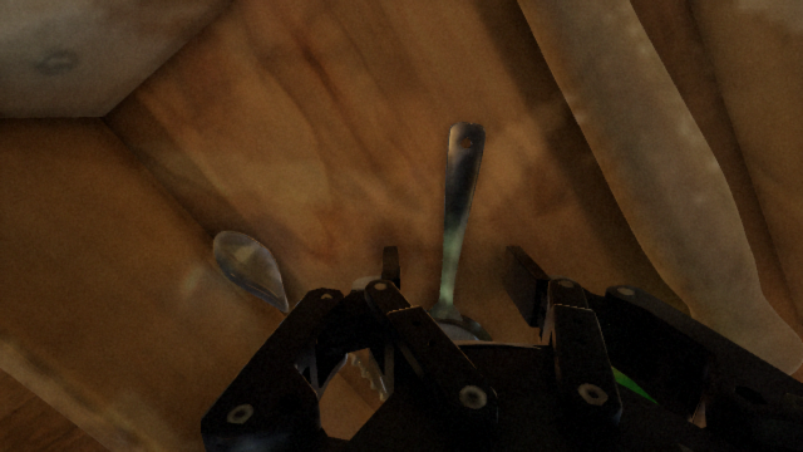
1. What left/right and up/down correction puts point (361, 47) dead ahead of the jaws?
left by 4.2 cm, up by 9.9 cm
2. Is point (443, 195) within a radius of 2 cm around the gripper fingertips?
no
3. What's the left/right, up/down, in/out move that gets the jaws onto point (363, 0)?
left by 4.1 cm, up by 11.7 cm, forward by 1.2 cm
4. Given the gripper's current pointing direction, how far ahead of the fingertips is point (361, 47)?
1.2 cm
